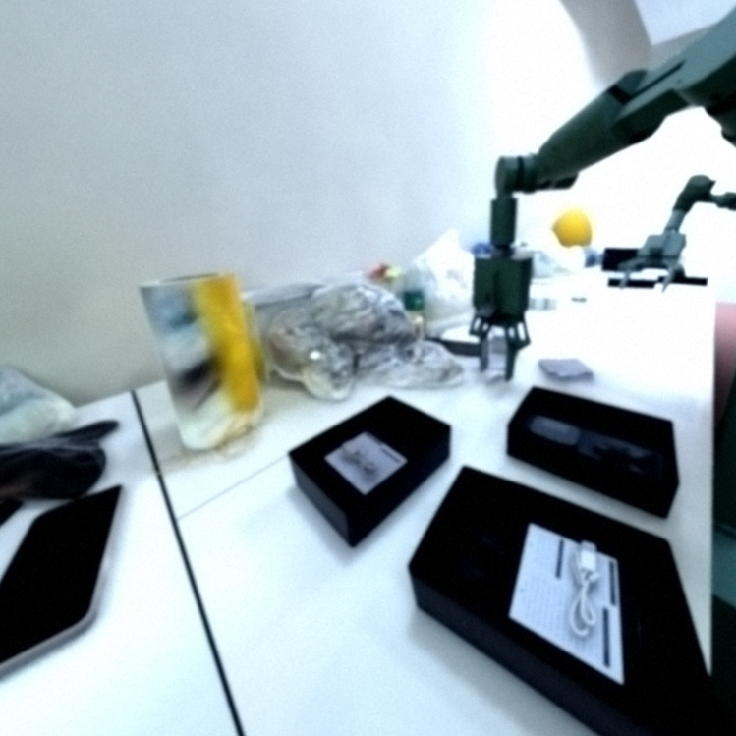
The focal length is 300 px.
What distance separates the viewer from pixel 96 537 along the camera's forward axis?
1.231 feet

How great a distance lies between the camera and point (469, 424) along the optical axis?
0.46 metres

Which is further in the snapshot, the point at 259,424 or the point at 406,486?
the point at 259,424

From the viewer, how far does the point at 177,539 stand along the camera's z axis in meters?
0.37

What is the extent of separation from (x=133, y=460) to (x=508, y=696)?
0.51 m

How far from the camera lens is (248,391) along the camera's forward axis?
0.51 m

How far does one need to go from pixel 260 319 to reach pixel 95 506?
36.9cm

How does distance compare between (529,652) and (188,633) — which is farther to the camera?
(188,633)

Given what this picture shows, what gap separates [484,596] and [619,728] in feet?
0.32

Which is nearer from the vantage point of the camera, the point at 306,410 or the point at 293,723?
the point at 293,723

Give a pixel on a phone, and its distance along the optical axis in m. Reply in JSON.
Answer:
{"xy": [61, 556], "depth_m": 0.361}

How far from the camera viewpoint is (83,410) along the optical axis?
2.153ft

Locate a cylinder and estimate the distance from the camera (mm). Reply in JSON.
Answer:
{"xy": [198, 365], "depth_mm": 444}

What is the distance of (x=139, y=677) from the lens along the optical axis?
0.28m

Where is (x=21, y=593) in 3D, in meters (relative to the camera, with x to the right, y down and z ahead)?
(-0.291, 0.180, 0.336)

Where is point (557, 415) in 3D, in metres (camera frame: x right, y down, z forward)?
(0.296, 0.060, 0.442)

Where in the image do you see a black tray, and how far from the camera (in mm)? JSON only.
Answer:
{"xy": [593, 437], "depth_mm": 400}

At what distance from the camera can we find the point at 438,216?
1.11 m

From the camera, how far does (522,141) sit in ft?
4.36

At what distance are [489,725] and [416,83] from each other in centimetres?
137.0
